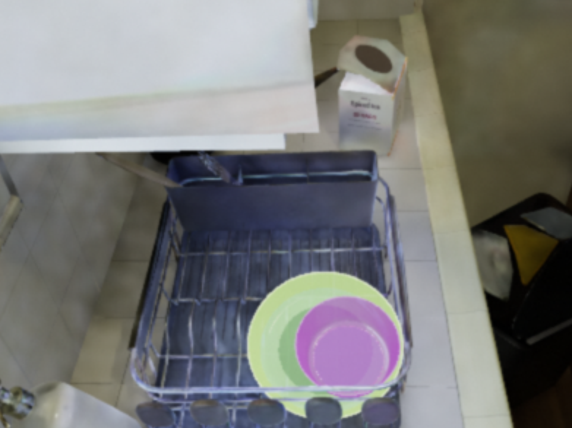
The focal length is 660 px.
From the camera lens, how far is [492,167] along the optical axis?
1848mm

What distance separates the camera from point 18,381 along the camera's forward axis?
2.421 feet

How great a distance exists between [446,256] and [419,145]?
0.906ft

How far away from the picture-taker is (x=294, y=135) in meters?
1.240

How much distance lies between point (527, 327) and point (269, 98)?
1071 mm

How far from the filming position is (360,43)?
3.826ft

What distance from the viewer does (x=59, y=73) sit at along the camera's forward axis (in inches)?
17.24

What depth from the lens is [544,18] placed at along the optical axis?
1530 millimetres

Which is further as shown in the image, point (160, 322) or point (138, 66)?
point (160, 322)

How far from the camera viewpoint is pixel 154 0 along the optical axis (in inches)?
15.60

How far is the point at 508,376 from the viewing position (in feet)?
4.921

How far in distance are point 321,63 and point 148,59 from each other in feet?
3.384

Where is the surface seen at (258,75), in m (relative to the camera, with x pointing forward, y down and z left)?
(0.428, -0.091, 0.018)

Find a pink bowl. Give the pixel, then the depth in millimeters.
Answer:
(340, 354), 792 millimeters

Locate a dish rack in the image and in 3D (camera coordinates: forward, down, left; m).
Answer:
(204, 319), at (0.918, 0.147, 0.115)

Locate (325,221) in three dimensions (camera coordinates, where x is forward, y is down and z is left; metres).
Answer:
(0.957, 0.011, -0.058)

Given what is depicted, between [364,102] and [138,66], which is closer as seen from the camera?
[138,66]

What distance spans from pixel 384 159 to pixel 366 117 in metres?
0.088

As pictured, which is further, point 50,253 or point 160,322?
point 160,322
